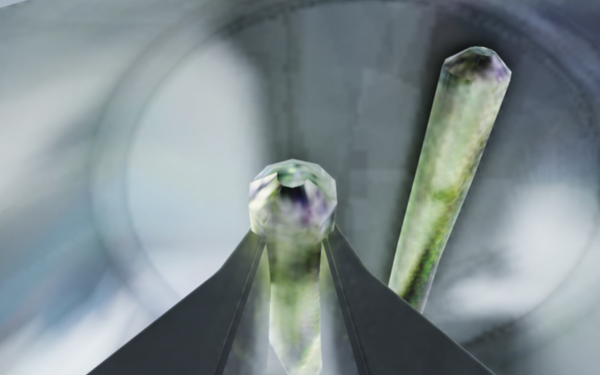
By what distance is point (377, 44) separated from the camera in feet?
0.36

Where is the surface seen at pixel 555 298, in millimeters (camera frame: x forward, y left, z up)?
(157, -90, -39)

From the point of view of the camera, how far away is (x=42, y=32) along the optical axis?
0.07 m

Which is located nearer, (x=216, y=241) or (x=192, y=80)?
(x=192, y=80)

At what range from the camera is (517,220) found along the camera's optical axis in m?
0.14

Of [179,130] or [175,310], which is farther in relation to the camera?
[179,130]

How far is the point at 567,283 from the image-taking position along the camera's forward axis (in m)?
0.15

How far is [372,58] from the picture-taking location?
113 mm

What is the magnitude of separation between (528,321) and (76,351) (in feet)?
0.52

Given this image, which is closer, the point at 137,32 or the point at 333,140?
the point at 137,32

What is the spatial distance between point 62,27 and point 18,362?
0.11 metres

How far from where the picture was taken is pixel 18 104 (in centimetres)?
8.5

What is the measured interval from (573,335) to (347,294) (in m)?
0.12

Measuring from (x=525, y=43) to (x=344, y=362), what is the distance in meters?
0.09

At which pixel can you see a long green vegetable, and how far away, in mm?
(443, 146), 111 mm

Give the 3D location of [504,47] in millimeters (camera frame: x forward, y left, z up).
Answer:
(108, -50, 34)

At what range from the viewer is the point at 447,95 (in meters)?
0.10

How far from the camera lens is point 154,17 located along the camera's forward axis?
0.293 ft
